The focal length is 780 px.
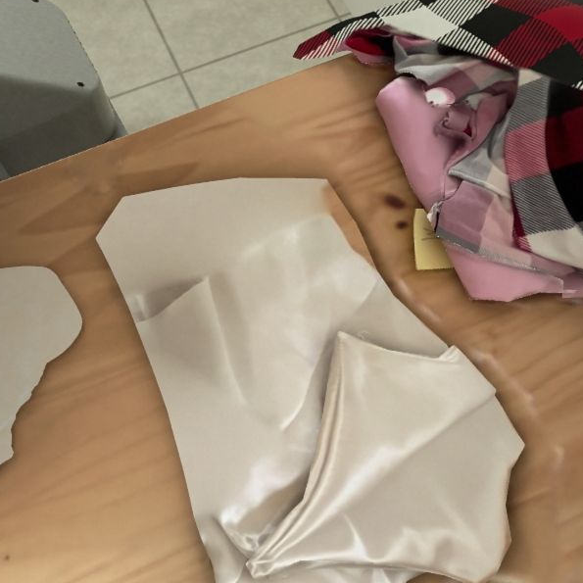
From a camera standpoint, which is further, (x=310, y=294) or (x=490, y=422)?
(x=310, y=294)

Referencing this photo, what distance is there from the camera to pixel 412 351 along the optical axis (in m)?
0.530

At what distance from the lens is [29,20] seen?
1.168m

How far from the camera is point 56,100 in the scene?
1.125m

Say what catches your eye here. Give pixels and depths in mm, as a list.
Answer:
- yellow paper note (427, 250): 573 mm
- pink fabric (411, 141): 594 mm

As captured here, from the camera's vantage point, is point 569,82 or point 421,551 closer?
point 421,551

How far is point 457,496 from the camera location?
48.2 cm

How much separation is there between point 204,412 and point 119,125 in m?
0.845

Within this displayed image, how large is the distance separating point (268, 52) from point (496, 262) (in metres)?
1.195

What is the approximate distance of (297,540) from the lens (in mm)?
465

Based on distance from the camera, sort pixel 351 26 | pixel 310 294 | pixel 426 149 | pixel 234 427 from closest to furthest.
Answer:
pixel 234 427
pixel 310 294
pixel 426 149
pixel 351 26

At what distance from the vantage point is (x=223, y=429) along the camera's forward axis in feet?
1.664

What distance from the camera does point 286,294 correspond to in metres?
0.541

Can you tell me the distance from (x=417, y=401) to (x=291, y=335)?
9.5cm

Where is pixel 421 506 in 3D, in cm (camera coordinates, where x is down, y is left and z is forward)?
(13.3, -8.0, 47.7)

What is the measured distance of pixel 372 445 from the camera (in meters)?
0.485

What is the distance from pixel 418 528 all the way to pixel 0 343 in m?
0.313

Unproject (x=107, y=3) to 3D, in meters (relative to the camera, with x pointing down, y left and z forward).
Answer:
(-0.619, 0.396, 1.686)
